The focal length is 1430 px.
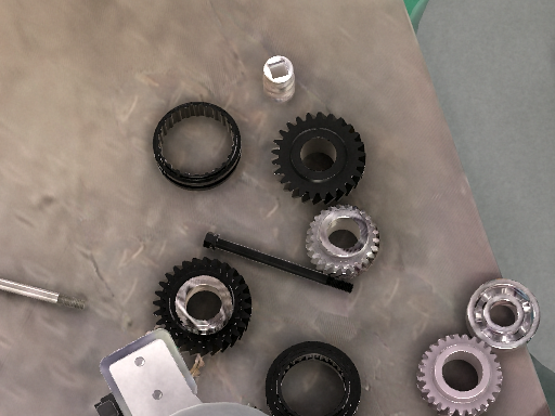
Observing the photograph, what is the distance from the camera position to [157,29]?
1117 mm

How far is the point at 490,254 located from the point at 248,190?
0.612ft

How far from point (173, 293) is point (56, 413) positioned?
0.396ft

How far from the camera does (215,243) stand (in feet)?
3.435

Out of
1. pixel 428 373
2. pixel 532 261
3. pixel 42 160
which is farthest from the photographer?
pixel 532 261

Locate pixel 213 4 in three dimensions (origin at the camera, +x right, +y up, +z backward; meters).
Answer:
(-0.051, 0.160, -1.124)

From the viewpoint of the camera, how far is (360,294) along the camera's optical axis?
41.21 inches

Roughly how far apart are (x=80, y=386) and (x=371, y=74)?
32.5 cm

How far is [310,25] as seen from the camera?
111.7 centimetres

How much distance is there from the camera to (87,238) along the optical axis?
106.3cm

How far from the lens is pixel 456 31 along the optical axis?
1.637 metres

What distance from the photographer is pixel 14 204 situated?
107.2cm

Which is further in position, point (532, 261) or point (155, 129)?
point (532, 261)

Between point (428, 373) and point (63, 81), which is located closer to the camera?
point (428, 373)

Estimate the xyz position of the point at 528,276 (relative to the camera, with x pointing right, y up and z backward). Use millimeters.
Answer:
(272, -74, -1543)

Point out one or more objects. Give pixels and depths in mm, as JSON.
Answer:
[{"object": "dark synchro sleeve", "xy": [181, 180], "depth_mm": 1059}, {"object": "grey helical gear", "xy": [430, 381], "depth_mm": 1006}, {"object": "silver helical gear", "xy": [363, 222], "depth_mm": 1032}, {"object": "large black helical gear", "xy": [299, 178], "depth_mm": 1046}, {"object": "long bolt", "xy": [5, 283], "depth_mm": 1043}, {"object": "steel ball bearing", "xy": [489, 330], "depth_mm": 1023}]

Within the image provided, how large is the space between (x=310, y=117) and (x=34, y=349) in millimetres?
265

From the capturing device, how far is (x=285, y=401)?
3.353 ft
